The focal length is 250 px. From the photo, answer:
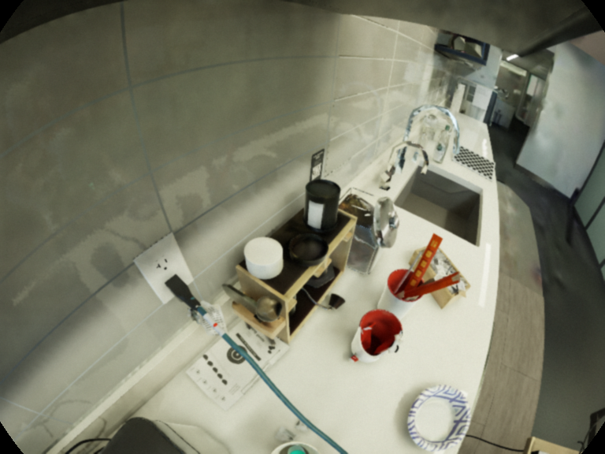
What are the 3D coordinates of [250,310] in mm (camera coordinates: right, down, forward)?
(-92, 146, 413)

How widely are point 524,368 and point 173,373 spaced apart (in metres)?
2.110

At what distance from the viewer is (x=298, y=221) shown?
0.516m

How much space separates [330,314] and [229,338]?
0.325 m

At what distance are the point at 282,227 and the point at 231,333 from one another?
270 mm

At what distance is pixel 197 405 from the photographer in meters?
0.386

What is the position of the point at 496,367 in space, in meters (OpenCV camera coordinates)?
(1.315, 0.952, 1.120)

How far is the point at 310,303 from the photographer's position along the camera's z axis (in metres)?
0.581

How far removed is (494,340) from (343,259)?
160.2 centimetres

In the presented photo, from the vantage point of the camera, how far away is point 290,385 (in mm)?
440

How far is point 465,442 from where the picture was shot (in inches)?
31.59

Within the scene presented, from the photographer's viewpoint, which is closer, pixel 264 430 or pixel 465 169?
pixel 264 430

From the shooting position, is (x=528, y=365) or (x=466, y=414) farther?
(x=528, y=365)

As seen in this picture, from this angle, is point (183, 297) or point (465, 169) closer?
point (183, 297)

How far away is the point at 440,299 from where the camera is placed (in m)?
0.575

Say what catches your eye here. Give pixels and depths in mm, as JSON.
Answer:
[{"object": "patterned bowl", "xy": [440, 430], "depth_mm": 344}]

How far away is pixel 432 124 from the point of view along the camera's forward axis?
4.687 ft

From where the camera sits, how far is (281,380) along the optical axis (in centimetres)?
44.8
